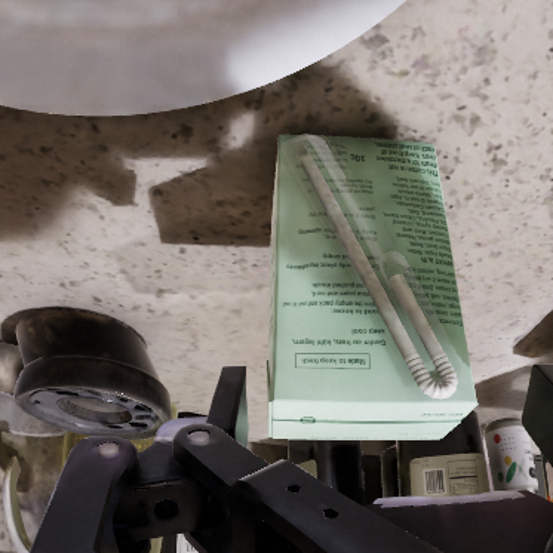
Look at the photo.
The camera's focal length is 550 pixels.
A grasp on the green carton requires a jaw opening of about 0.062 meters.
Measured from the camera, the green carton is 0.165 meters away.
